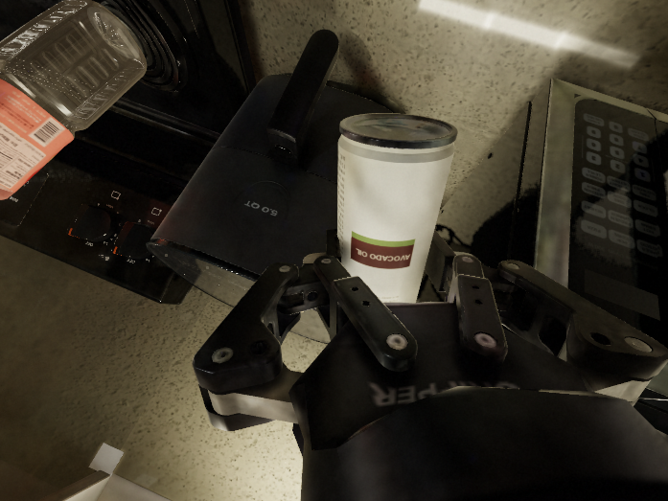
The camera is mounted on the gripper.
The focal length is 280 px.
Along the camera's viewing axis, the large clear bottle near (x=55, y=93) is 295 mm out.
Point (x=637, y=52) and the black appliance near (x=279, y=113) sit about 327 mm from each other.
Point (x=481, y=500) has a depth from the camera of 34 mm.
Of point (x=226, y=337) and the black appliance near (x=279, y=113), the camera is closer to point (x=226, y=337).
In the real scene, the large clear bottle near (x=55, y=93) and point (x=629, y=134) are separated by 549 mm, point to point.
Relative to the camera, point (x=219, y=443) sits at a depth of 451 mm.
